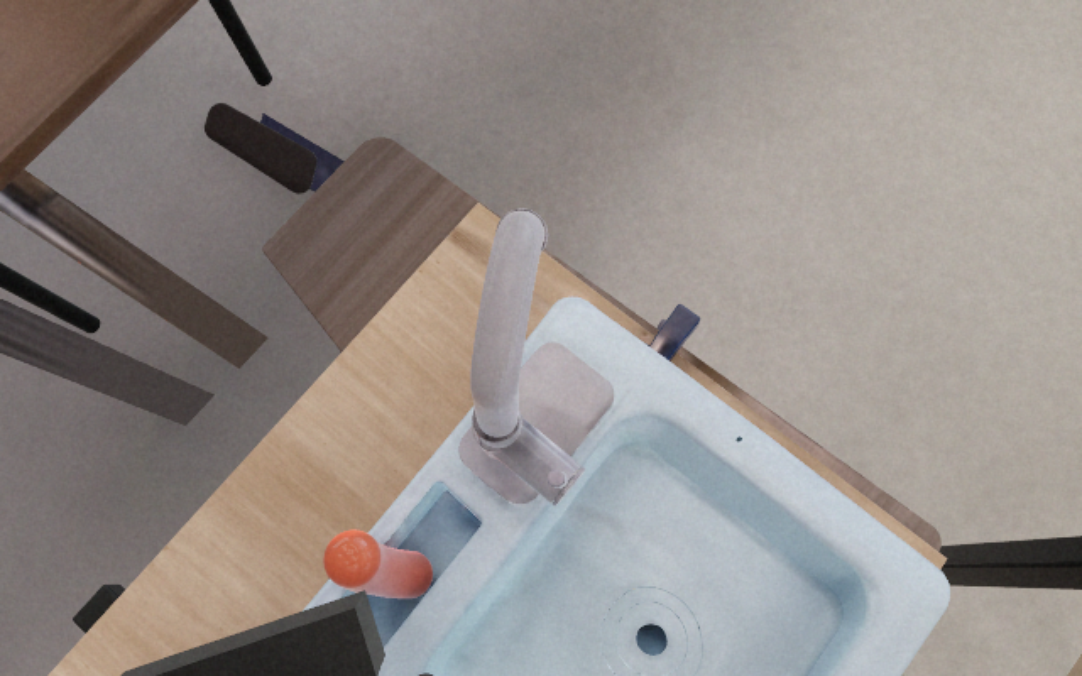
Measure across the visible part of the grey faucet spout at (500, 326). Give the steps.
True span ≈ 2.0 cm
Opposite edges: (476, 323), (527, 330)
Apparent span = √((527 − 476)² + (330 − 323)²) = 51 px
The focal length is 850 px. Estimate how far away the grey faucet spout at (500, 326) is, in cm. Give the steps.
Distance from the camera = focal length × true span / apparent span = 850 × 2.0 / 51 = 33.3 cm
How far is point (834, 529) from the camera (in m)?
0.46
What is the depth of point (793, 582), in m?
0.51
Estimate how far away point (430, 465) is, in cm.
47.4
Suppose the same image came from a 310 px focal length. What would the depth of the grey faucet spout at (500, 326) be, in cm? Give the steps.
Distance from the camera = focal length × true span / apparent span = 310 × 2.0 / 51 = 12.2 cm
